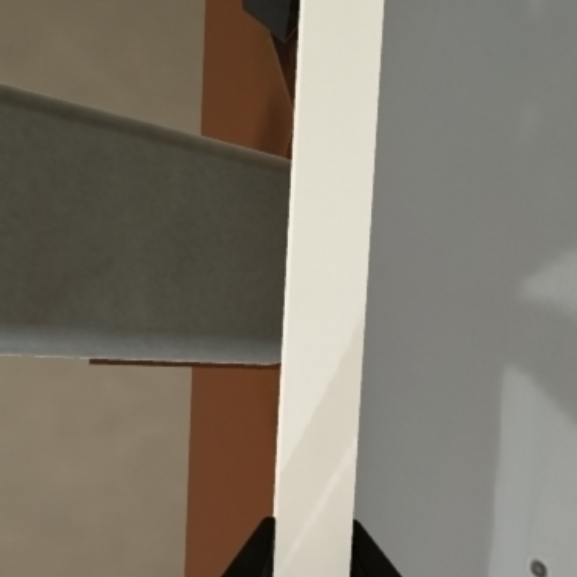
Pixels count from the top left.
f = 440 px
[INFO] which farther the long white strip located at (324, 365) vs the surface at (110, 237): the surface at (110, 237)
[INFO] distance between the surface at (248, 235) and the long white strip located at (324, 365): 10.3 inches
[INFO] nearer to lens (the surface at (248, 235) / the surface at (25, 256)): the surface at (25, 256)
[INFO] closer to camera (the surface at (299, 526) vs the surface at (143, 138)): the surface at (299, 526)
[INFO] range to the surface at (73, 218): 11.8 inches
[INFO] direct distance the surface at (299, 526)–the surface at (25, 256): 10.5 inches
